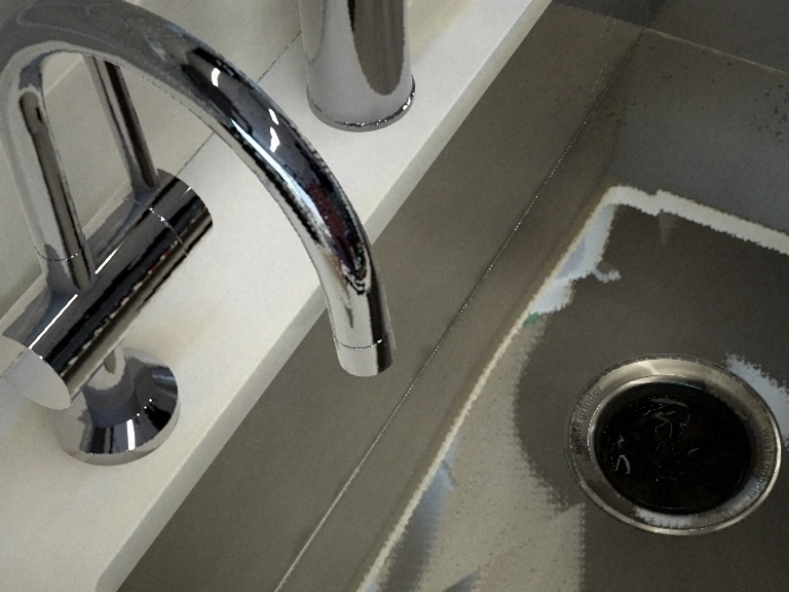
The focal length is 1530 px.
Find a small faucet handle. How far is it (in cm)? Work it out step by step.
Position in the image: (132, 154)
Edge pixels: (109, 126), (137, 115)
Size in the image = √((137 - 109)² + (126 - 115)²) = 30 px
True size ≈ 1.1 cm
Distance from the camera = focal length · true size / size in the image = 1530 · 1.1 / 30 = 56.1 cm
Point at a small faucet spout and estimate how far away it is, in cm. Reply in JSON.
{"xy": [303, 169], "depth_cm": 40.4}
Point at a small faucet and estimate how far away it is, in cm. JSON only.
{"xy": [77, 339], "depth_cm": 54.0}
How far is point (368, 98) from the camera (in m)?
0.693
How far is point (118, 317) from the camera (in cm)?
55.4
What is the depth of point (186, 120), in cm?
68.4
